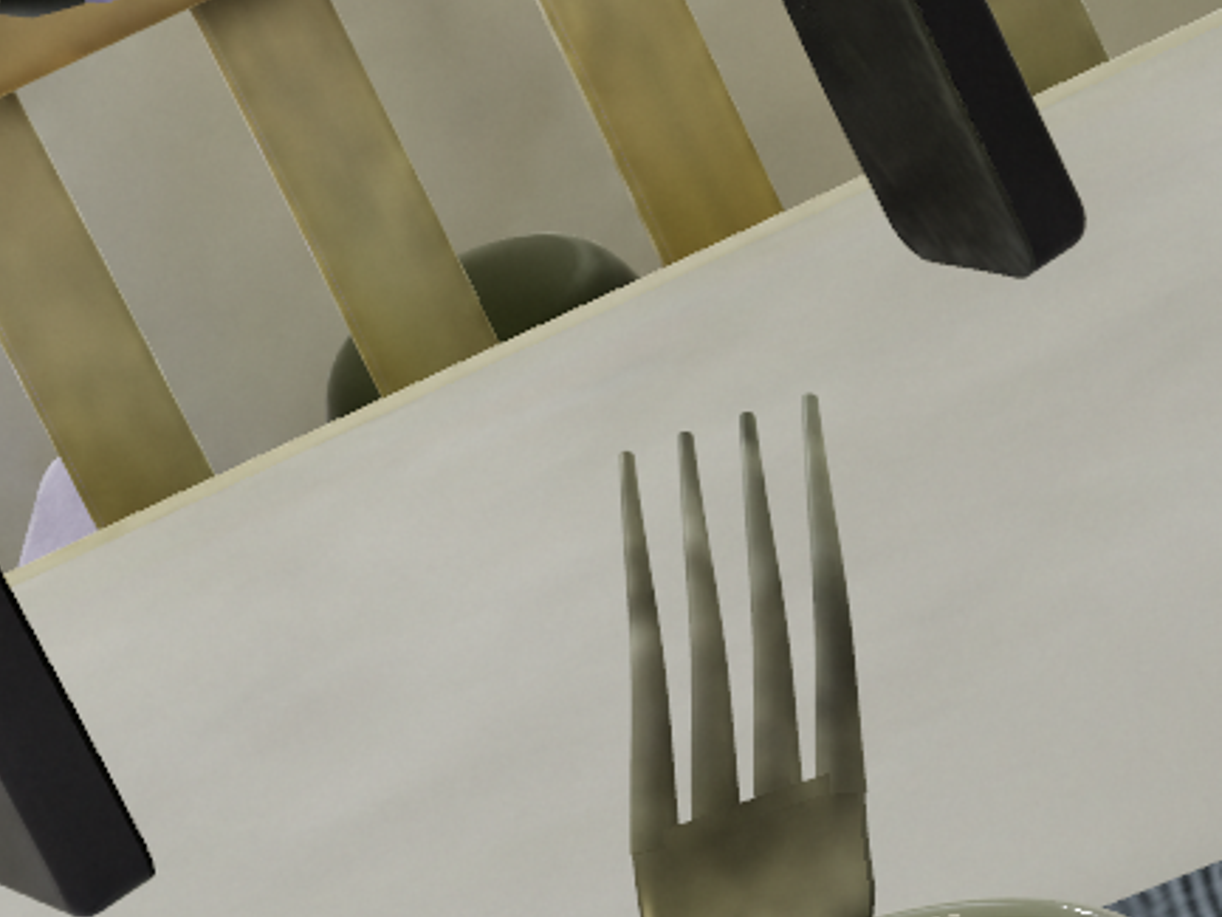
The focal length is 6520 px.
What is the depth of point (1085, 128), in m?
1.122
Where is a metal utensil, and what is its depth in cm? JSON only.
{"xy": [752, 909], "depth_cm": 56.2}
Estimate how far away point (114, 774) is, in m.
1.050
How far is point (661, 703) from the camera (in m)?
0.570
